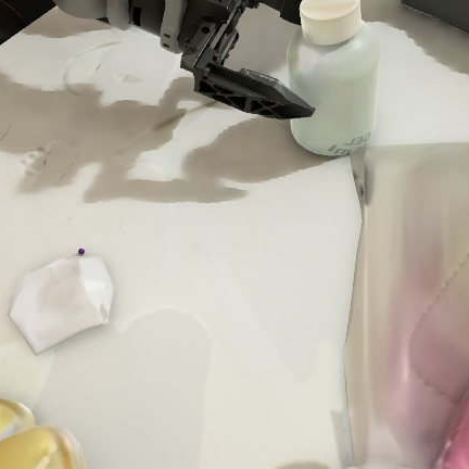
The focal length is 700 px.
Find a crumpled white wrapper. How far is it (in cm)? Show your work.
Position in the image: (45, 303)
Opposite edges: (13, 322), (110, 277)
Span in the image = √((110 − 13)² + (322 − 277)²) = 107 px
Real span ≈ 6.9 cm
Depth = focal length × real span ÷ span in the image = 700 × 6.9 ÷ 107 = 45.1 cm
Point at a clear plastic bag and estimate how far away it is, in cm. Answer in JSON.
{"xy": [461, 303], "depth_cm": 41.3}
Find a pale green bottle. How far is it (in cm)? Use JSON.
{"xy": [324, 84], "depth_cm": 44.9}
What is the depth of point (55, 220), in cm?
51.3
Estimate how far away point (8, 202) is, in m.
0.532
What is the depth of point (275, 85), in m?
0.441
